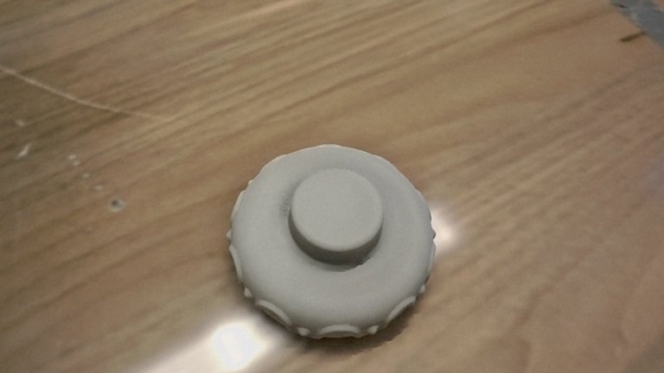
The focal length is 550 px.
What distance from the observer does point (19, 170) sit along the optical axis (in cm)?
17.7

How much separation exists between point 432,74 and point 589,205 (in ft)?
0.242

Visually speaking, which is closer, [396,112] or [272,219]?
[272,219]

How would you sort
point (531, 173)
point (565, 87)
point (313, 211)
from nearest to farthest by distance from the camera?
point (313, 211) < point (531, 173) < point (565, 87)

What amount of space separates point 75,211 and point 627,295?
0.570ft

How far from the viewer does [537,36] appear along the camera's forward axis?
0.746ft

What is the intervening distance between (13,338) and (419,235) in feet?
0.380

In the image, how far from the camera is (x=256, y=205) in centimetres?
15.8

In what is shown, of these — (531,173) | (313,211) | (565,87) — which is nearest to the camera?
(313,211)

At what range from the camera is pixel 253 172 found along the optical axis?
0.184 m

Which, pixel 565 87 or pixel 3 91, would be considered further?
pixel 565 87

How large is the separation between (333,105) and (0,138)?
0.113 m

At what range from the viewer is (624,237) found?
182 millimetres

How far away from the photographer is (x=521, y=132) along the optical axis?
7.93 inches

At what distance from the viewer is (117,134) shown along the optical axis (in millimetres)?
187

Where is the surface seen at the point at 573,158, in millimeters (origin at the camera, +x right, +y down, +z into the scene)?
(86, -10, 197)

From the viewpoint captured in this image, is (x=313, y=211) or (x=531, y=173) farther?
(x=531, y=173)

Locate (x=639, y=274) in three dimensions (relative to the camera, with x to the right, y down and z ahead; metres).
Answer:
(0.098, 0.028, 0.176)

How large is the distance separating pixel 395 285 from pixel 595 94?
0.405 feet

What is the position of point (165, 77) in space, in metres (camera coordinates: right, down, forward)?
(-0.061, -0.040, 0.201)

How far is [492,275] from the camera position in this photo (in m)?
0.172

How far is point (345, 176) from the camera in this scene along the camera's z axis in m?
0.154

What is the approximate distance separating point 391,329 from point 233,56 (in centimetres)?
11.7
